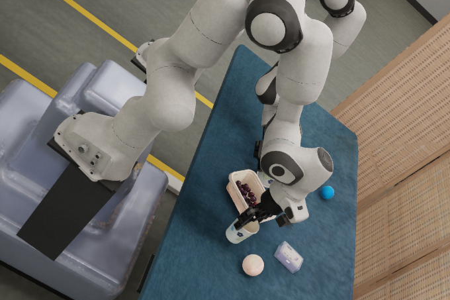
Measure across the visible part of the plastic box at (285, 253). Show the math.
Actual span: about 9.4 cm
Edge pixels: (278, 246), (299, 267)
Span in the image = sqrt((299 - 278)^2 + (267 - 246)^2) = 30 px
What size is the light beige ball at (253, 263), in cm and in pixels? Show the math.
Actual span: about 6.1 cm
Edge pixels: (245, 272), (260, 257)
Span in the image = sqrt((260 - 245)^2 + (272 - 257)^2) = 21 px
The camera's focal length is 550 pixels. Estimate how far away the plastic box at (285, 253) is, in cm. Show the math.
Distance from the camera = focal length * actual span / span in the image = 550 * 9.4 / 30 = 172.3 cm
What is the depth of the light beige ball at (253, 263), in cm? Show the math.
Distance from the camera = focal length * actual span / span in the image = 550 * 6.1 / 21 = 159.8 cm
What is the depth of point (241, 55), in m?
2.231
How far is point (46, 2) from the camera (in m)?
2.788
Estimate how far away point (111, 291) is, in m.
1.829
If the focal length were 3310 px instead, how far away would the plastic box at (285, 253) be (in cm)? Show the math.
Distance from the camera = focal length * actual span / span in the image = 3310 * 9.4 / 30 = 1037.1 cm
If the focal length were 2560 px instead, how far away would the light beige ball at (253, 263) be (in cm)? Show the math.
Distance from the camera = focal length * actual span / span in the image = 2560 * 6.1 / 21 = 743.6 cm
